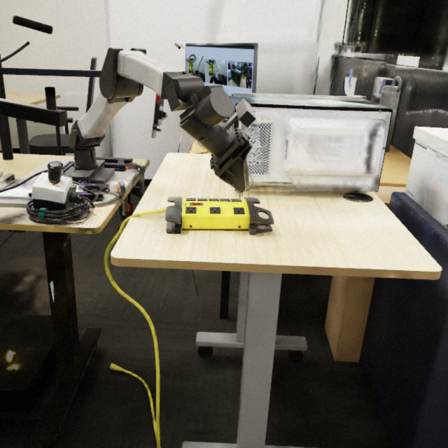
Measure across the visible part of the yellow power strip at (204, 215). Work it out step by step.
Physical size ~ 25.0 cm
Edge pixels: (165, 215), (272, 216)
Size in the image = sqrt((272 - 165)**2 + (216 - 215)**2) = 107 px
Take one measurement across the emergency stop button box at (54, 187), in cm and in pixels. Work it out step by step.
Physical size ~ 10.5 cm
Edge pixels: (31, 198), (72, 179)
Size in the image = sqrt((72 - 31)**2 + (198 - 179)**2) = 45 px
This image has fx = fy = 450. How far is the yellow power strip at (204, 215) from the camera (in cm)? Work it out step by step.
Depth = focal length * physical size / size in the image = 450 * 25.0 / 107 = 105.1 cm
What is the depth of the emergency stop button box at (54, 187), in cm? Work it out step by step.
Depth = focal length * physical size / size in the image = 450 * 10.5 / 45 = 105.0 cm
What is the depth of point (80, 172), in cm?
131.3
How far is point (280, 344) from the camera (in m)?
1.865
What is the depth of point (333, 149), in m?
1.233
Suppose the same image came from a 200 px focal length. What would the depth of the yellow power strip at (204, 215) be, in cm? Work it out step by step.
Depth = focal length * physical size / size in the image = 200 * 25.0 / 107 = 46.7 cm
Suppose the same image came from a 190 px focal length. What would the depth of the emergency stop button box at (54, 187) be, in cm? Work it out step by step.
Depth = focal length * physical size / size in the image = 190 * 10.5 / 45 = 44.3 cm
